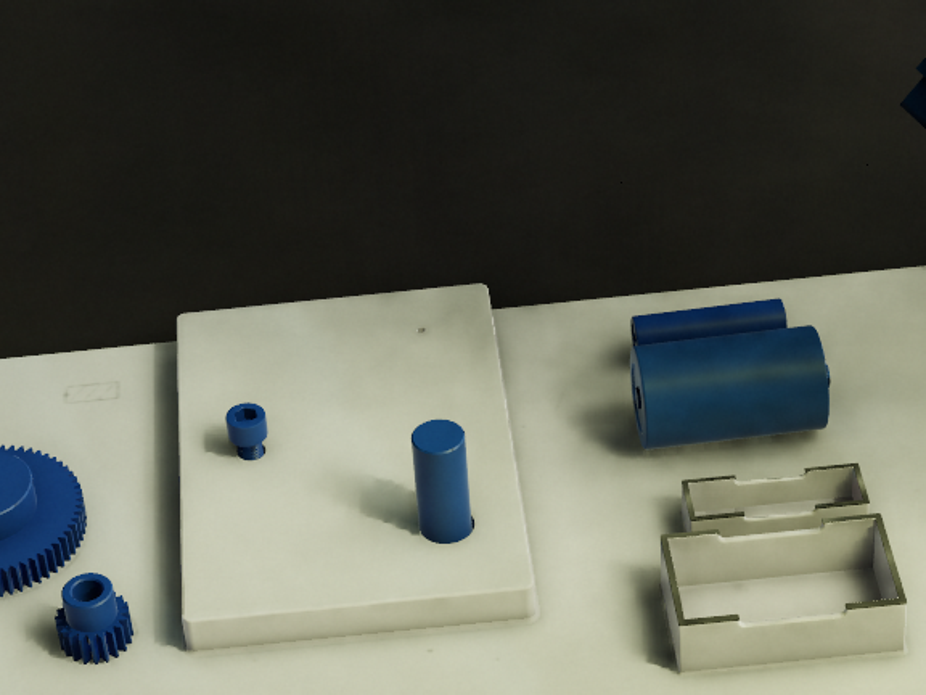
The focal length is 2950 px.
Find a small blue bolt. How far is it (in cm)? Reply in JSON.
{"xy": [246, 425], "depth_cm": 92.0}
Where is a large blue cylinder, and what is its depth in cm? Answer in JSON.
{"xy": [754, 383], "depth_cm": 91.5}
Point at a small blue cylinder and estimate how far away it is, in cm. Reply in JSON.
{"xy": [444, 441], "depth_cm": 87.3}
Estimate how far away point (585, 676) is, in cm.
86.1
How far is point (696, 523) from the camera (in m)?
0.892
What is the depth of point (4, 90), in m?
1.146
